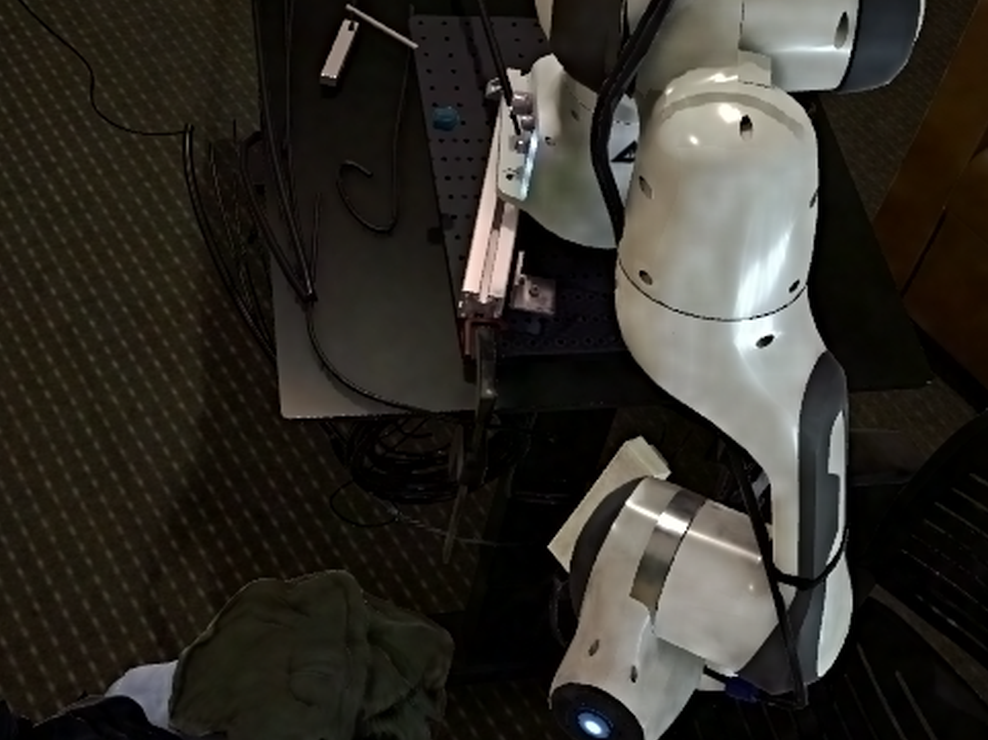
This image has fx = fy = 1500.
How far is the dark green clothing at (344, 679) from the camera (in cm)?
112.2
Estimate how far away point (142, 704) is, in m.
1.098
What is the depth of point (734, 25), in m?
0.802
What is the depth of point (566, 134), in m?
1.291
